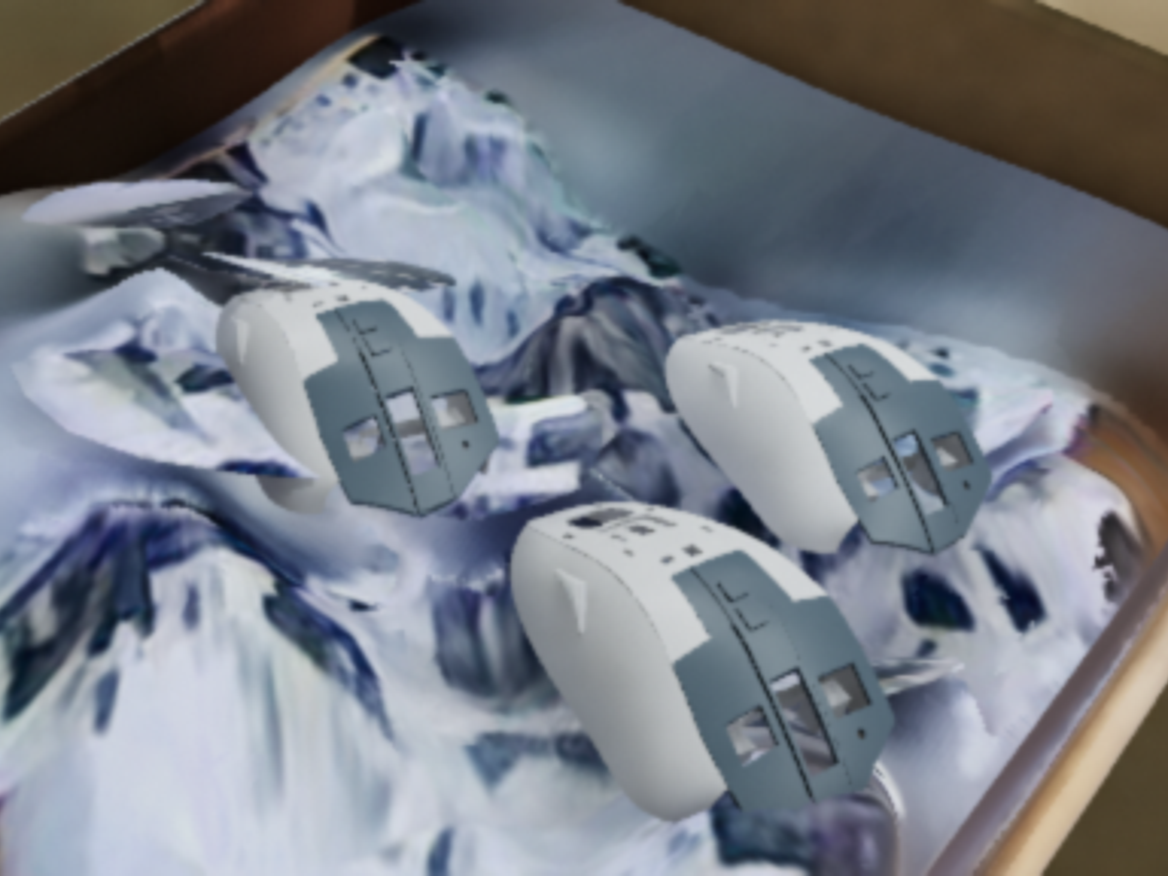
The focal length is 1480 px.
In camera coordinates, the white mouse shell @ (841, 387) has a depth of 44.2 centimeters.
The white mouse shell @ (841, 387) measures 8.3 centimeters across.
